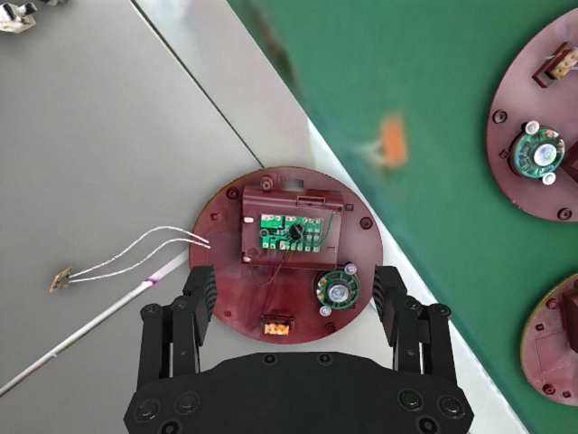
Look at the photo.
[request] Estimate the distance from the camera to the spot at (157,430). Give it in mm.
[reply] 89mm.
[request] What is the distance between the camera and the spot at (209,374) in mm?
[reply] 103mm.
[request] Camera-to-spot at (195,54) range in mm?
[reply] 197mm.
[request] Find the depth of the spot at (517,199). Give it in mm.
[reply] 223mm.
